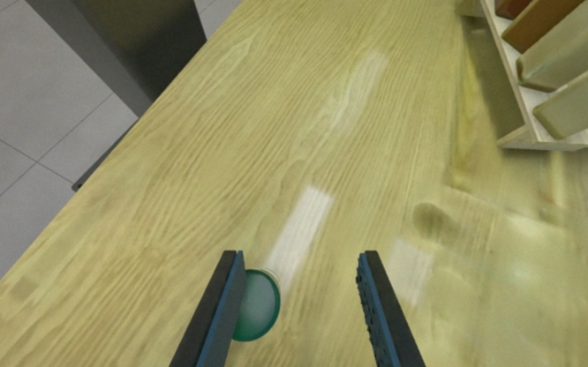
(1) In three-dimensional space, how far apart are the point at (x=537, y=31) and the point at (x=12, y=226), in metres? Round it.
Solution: Best guess: 1.51 metres.
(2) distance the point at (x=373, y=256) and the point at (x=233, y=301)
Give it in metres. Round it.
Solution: Estimated: 0.06 metres.
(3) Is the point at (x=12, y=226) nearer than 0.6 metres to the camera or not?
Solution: no
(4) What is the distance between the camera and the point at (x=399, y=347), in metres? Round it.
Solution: Roughly 0.07 metres.
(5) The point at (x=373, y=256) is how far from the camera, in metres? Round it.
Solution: Around 0.11 metres.
